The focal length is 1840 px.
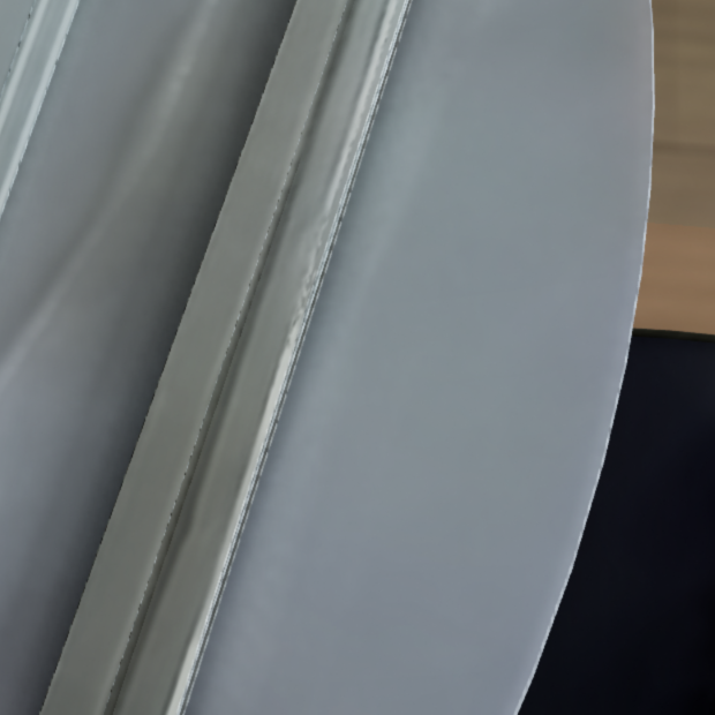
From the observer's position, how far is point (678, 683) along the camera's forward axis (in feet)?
2.610

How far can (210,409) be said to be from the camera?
525 mm

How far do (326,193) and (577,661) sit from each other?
317 mm

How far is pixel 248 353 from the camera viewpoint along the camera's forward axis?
534 millimetres

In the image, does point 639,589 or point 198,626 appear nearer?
point 198,626

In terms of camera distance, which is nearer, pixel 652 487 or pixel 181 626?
pixel 181 626

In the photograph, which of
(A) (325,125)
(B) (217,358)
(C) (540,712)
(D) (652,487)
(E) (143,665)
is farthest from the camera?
(D) (652,487)

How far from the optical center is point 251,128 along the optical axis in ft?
1.895

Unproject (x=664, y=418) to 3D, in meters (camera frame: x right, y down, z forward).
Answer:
(0.144, 0.028, 0.863)

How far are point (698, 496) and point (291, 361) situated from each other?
0.358 meters

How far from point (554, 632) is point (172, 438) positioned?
33.7cm

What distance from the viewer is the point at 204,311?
541 mm

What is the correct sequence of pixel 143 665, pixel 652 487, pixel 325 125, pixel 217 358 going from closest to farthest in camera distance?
pixel 143 665 → pixel 217 358 → pixel 325 125 → pixel 652 487

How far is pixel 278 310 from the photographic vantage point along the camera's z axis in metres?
0.542

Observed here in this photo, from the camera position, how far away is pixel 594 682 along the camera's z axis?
2.613 ft

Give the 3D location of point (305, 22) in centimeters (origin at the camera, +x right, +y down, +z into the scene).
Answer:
(-1.7, -11.0, 60.1)

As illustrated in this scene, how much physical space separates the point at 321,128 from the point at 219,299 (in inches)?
2.81

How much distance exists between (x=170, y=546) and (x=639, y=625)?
1.184 ft

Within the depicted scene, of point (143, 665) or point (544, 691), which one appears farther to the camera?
point (544, 691)

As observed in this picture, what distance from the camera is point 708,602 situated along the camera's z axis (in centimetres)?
81.6

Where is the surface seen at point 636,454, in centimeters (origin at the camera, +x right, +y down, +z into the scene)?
(12.9, 4.5, 85.4)

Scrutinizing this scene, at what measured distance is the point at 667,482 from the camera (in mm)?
846

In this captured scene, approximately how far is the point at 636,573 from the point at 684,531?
0.104ft
